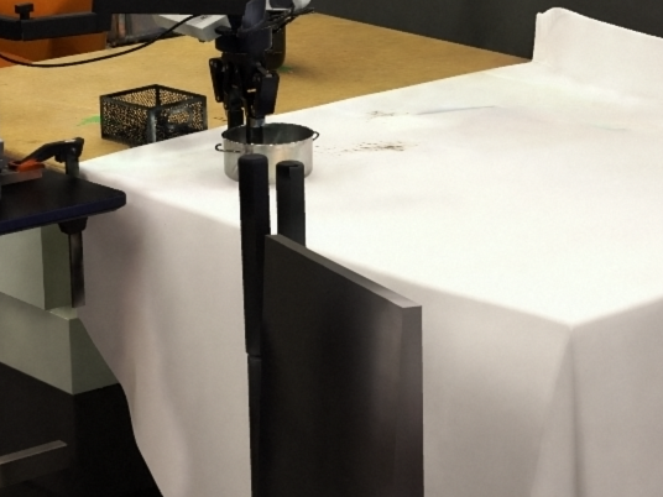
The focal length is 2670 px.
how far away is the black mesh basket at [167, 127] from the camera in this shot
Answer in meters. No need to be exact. 3.6 m.
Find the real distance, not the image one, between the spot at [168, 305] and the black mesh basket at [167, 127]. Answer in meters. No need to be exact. 0.4 m.
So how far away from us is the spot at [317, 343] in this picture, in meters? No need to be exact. 2.8 m.
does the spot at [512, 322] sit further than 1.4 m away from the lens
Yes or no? Yes.
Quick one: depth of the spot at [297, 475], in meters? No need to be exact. 2.8 m.
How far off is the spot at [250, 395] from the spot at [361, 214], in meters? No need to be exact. 0.4 m.
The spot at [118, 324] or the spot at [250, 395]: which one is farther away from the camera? The spot at [118, 324].
